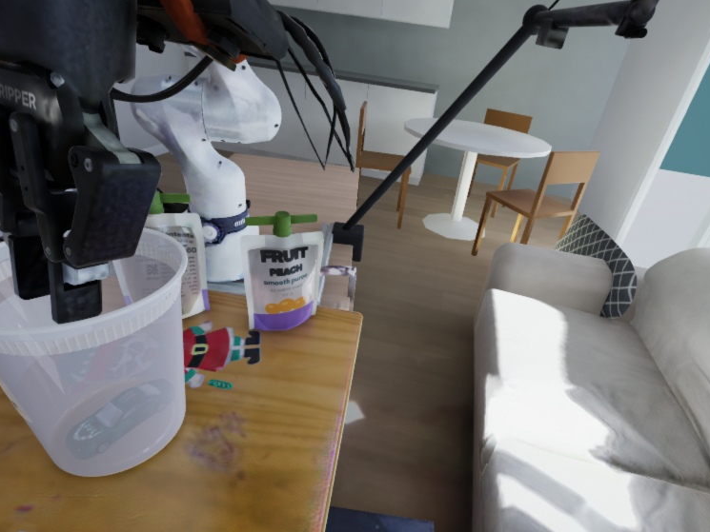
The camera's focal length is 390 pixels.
camera to the checked cushion at x=620, y=288 distance pls
Measure in millimetres. Return JSON.
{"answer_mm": 1482}

Is point x=103, y=478 more than 200 mm from where the picture was taken? Return JSON.
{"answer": true}

I need to know which of the drink pouch at x=284, y=277 and point x=57, y=497 is farther from the camera. Return JSON.
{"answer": "drink pouch at x=284, y=277"}

How far does point x=307, y=456 lie from the point of view of this shot, in millimetres? Return JSON.
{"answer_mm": 295}

what is distance of point x=275, y=112 to the camera
Measure in millimetres. Return JSON.
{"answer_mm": 726}

